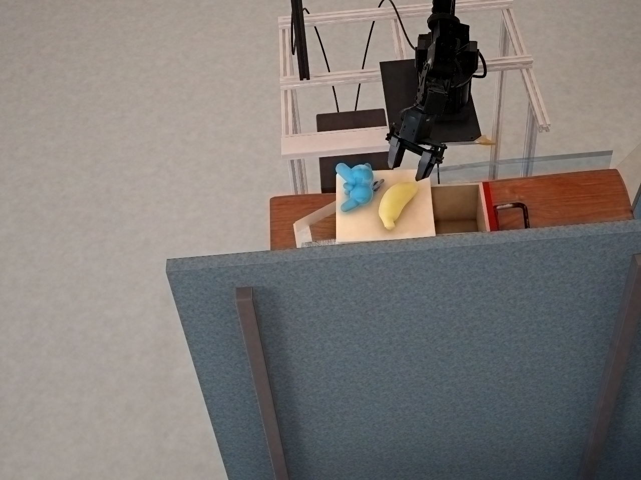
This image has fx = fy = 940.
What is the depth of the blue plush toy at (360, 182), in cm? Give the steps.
True span: about 6.2 cm
Edge pixels: (358, 165), (363, 204)
Apparent span = sqrt((363 - 358)^2 + (204 - 165)^2) = 39 px
Depth = focal length * true span / apparent span = 940 * 6.2 / 39 = 149.4 cm
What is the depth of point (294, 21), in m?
1.752
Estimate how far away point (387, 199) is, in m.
1.430
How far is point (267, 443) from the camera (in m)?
1.397
